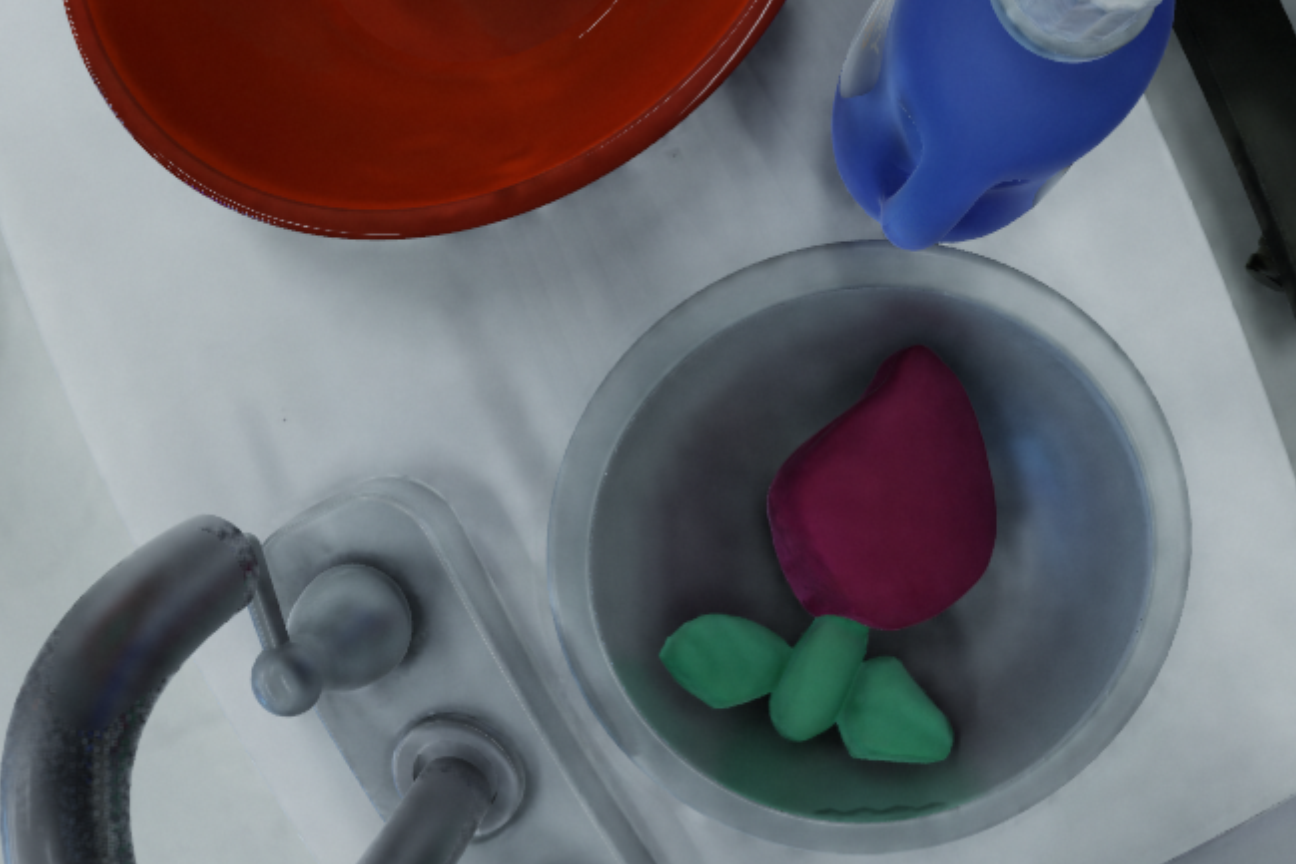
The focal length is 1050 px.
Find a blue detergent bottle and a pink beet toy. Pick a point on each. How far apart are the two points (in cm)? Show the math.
Blue detergent bottle: at (919, 88), depth ≈ 15.4 cm
Pink beet toy: at (895, 563), depth ≈ 27.3 cm
Difference in the image plane ≈ 9.4 cm
Depth difference = 27.3 - 15.4 = 11.9 cm
Total distance = √(difference in the image plane² + depth difference²) = √(9.4² + 11.9²) = 15.2 cm
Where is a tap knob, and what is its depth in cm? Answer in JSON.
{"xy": [332, 623], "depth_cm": 21.6}
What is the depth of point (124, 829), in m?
0.113
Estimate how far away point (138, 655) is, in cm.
12.9
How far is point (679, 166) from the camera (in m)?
0.248
